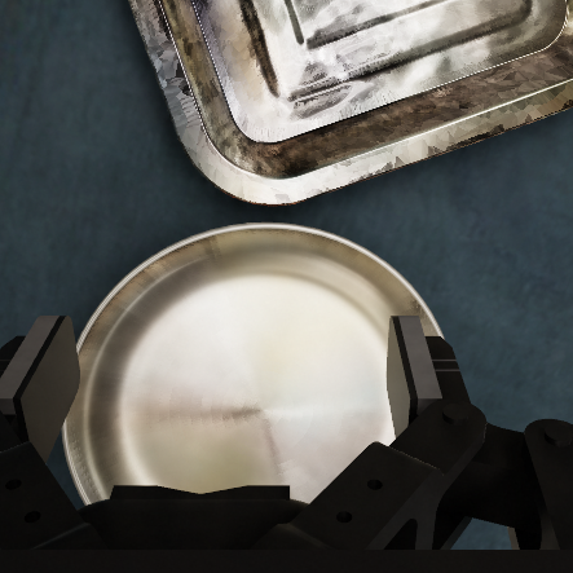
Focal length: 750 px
Query: So how far away from us is pixel [38, 489] in this picture (metres)? No need to be exact. Leave out the unit.
Result: 0.12
Query: So how far away from us is pixel [400, 124] in this picture (metres)? No need to be exact. Leave out the unit.
Result: 0.30
Query: So how far away from us is pixel [79, 532] in this picture (metres)? No need to be exact. Leave out the unit.
Result: 0.11
Query: So how far away from us is pixel [355, 128] in this picture (metres)? No need to be exact. Leave out the unit.
Result: 0.30
